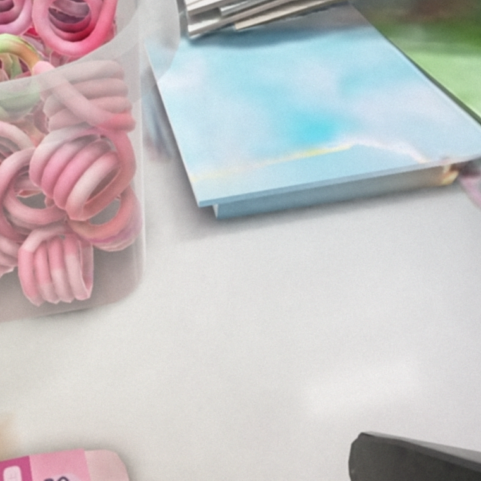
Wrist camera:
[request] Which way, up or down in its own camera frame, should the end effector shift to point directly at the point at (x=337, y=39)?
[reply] up
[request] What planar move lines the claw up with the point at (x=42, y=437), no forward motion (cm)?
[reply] 6 cm to the left / 7 cm down
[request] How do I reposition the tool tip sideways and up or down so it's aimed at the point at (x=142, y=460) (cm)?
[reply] 1 cm to the left / 8 cm down
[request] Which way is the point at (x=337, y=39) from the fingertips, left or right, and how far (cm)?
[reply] 11 cm to the right
